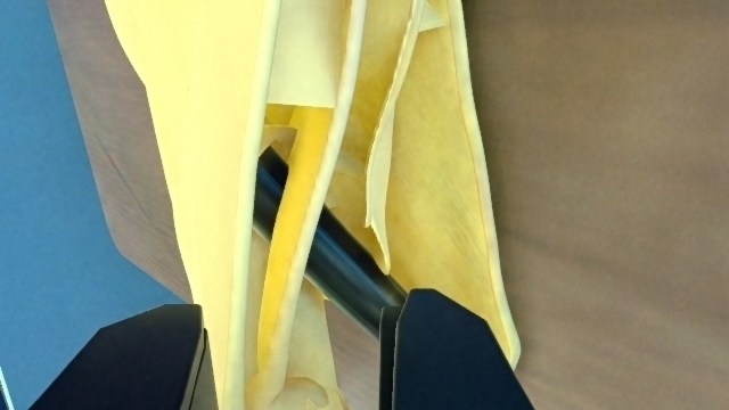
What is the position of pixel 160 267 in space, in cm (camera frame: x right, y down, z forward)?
(-8.2, 2.5, 31.2)

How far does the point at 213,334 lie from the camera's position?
0.120 m

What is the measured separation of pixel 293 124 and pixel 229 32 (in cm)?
4.2

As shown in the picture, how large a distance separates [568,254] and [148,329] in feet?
0.218

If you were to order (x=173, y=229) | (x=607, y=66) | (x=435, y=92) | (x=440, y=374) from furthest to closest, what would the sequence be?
(x=173, y=229), (x=435, y=92), (x=607, y=66), (x=440, y=374)

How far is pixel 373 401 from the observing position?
0.624 feet

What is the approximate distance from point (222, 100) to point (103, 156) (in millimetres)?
240

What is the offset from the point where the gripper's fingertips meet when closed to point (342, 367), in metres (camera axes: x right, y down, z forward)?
(0.002, 0.024, 0.108)

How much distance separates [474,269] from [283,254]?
0.035m

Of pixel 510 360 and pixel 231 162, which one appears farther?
pixel 510 360

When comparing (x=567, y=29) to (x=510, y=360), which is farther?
(x=510, y=360)

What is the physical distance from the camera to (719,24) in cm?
8.8

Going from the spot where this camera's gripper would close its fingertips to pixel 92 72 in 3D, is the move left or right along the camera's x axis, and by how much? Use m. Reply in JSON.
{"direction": "left", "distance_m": 0.099}

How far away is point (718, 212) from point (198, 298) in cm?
8.6

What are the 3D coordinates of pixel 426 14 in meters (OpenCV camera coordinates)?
(0.010, -0.030, 0.121)

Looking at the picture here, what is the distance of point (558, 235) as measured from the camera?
0.120 metres

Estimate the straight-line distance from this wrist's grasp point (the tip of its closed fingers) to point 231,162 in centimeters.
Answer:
2.9

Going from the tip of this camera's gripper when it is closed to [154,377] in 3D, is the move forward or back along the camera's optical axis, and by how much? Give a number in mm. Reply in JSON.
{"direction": "back", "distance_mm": 18}

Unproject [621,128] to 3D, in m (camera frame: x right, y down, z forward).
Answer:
(0.034, -0.010, 0.104)

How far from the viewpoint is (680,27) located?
92mm

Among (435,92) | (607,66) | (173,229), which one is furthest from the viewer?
(173,229)

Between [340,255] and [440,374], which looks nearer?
[440,374]

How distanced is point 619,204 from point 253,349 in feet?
0.203

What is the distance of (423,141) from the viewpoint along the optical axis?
0.134 meters

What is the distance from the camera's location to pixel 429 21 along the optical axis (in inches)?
4.72

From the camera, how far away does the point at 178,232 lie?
17.1 cm

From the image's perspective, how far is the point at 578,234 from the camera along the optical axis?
4.58 inches
